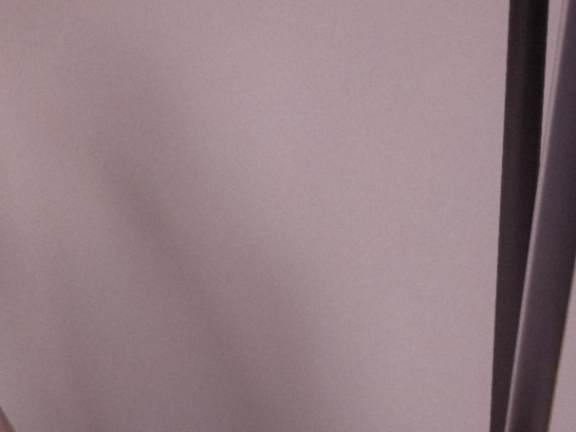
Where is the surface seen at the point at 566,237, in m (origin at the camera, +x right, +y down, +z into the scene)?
(0.016, 0.001, 0.039)

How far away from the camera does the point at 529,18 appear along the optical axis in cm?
4.9

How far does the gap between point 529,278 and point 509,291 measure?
0.012 m

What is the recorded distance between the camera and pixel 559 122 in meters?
0.037

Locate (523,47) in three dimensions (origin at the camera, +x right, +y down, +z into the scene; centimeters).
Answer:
(1.8, -1.3, 5.0)

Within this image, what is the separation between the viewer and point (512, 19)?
50 mm

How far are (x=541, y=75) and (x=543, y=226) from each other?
1.6 cm

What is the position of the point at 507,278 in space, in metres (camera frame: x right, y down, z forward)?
(0.018, 0.005, 0.053)

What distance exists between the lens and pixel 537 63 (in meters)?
0.050

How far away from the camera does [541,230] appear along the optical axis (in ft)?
0.130

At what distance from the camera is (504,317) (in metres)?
0.054

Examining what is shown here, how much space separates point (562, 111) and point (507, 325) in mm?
23

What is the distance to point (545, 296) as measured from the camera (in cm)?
4.1

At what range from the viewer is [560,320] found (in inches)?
1.61

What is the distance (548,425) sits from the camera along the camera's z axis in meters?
0.044
